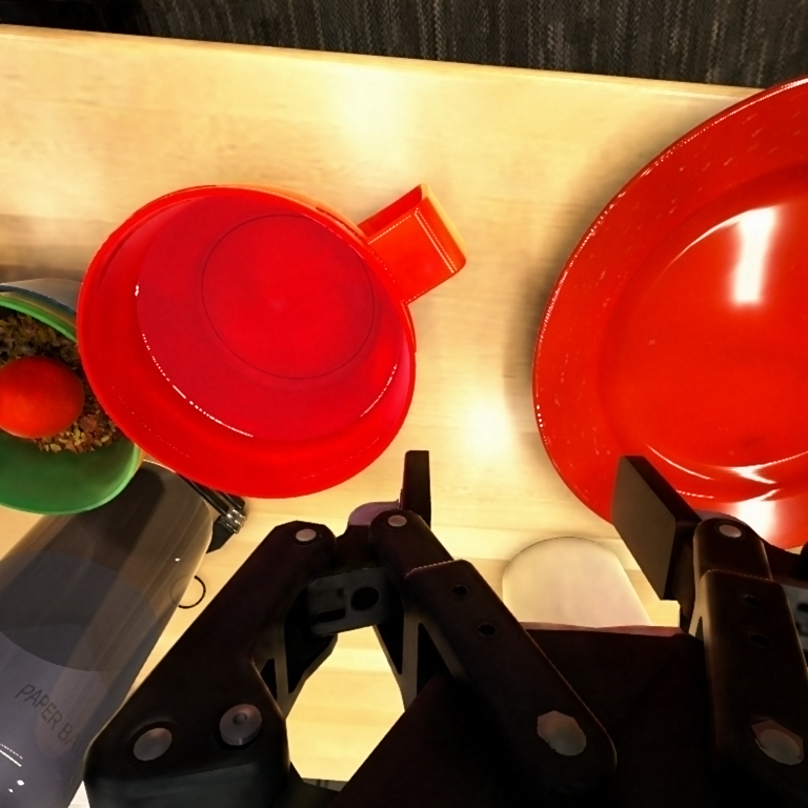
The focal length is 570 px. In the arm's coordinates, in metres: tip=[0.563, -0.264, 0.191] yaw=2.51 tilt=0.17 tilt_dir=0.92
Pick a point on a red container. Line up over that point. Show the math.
Red container: pixel (235, 369)
Going straight down, the gripper lands at: (478, 302)
Error right in the image ≈ -0.121 m
Error up in the image ≈ -0.021 m
Image right, in the arm's axes = (cos(yaw), sin(yaw)) = (cos(2.51), sin(2.51)) = (-0.807, 0.590)
Image up, in the arm's axes = (-sin(yaw), cos(yaw)) = (-0.590, -0.807)
Move = error right × image right + error up × image up = -0.121 × (-0.807, 0.590) + (-0.021) × (-0.590, -0.807) = (0.110, -0.054) m
New position = tip + move = (0.563, -0.264) + (0.110, -0.054) = (0.673, -0.318) m
Distance to move = √(0.110² + (-0.054)²) = 0.123 m
Lined up to begin with (within 0.02 m)? 0.123 ≥ 0.02, so no
